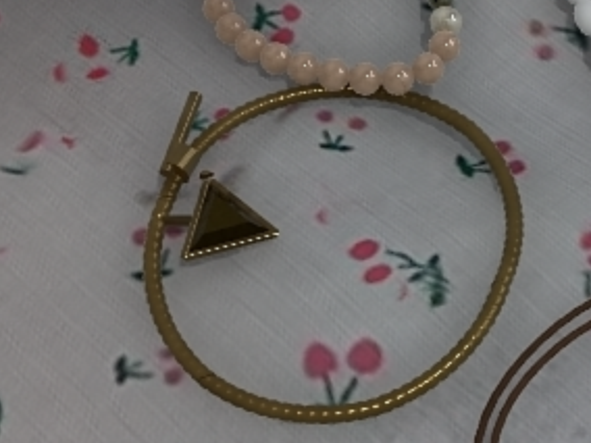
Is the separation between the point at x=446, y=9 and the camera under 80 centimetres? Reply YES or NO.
YES.

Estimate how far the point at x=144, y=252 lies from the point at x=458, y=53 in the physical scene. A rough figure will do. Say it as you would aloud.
Eight centimetres.

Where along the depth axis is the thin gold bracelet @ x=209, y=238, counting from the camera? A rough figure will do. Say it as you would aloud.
Thirty-seven centimetres.

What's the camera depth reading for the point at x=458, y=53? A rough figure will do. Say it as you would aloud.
Forty centimetres.

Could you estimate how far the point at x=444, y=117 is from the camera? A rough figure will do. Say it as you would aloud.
Thirty-nine centimetres.

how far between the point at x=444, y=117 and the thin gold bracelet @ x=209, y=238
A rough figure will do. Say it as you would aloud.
Six centimetres.

